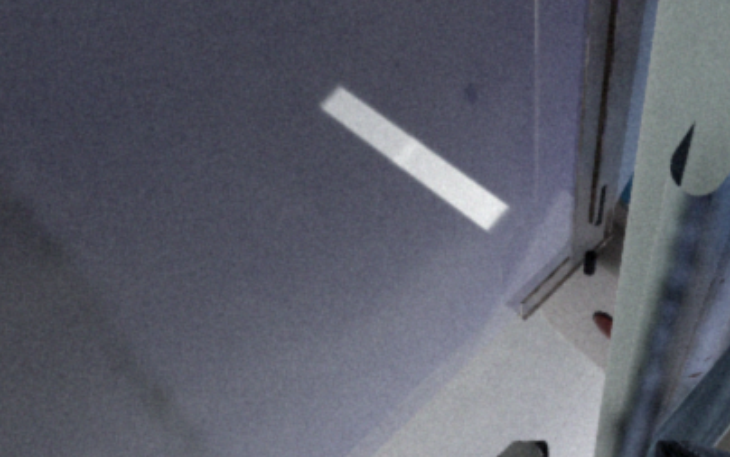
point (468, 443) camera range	29 centimetres
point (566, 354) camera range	32 centimetres
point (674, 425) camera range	10 centimetres
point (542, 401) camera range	34 centimetres
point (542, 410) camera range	35 centimetres
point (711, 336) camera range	8 centimetres
